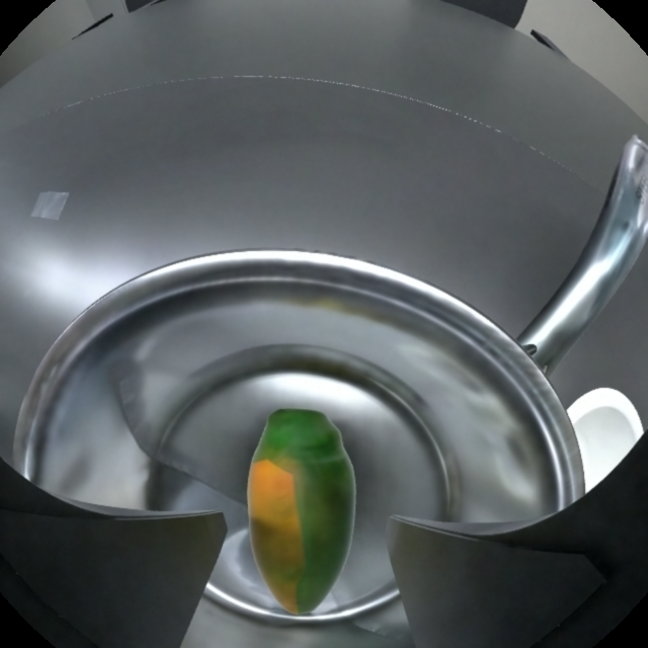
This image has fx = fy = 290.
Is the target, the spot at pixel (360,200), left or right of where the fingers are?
right
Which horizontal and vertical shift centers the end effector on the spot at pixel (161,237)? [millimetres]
left 94 mm; up 116 mm
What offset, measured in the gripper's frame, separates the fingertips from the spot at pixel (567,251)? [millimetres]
right 190 mm; up 116 mm; forward 91 mm
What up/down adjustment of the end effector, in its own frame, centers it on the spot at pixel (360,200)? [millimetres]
up 134 mm
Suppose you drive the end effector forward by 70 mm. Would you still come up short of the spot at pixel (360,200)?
yes
